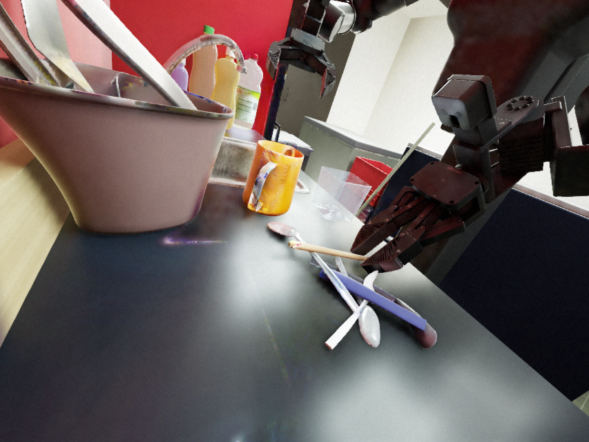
Checking pixel x=204, y=129 against the thin wooden rod located at x=332, y=253, the farther from the camera turns out to be the thin wooden rod located at x=332, y=253.
As far as I can tell, the dark blue utensil located at x=355, y=291 is 0.27 metres from the camera.
When the slim utensil located at x=423, y=337 and the clear box located at x=338, y=202 are compared by camera distance, the farther is the clear box.
From the orange mug located at x=276, y=197 to pixel x=454, y=209 it is 0.24 metres.
Pixel x=398, y=312 appears at a camera distance of 0.26 metres.
